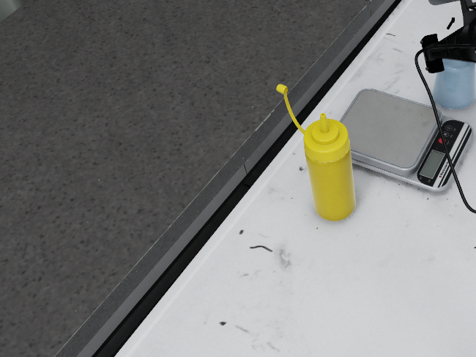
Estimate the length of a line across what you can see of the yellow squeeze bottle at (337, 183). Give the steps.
Actual size ≈ 6.1 cm
Endpoints: (311, 187), (353, 182)
Apparent size = √((353 - 311)² + (187 - 182)²) = 42 px
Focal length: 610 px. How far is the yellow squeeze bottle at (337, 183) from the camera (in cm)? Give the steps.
Distance = focal length × actual size / apparent size = 610 × 6.1 / 42 = 88.6 cm
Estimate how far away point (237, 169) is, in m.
0.918
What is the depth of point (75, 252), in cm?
81.6
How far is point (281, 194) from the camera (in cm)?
96.1
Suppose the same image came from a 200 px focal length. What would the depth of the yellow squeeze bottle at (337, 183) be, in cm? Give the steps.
Distance = focal length × actual size / apparent size = 200 × 6.1 / 42 = 29.0 cm
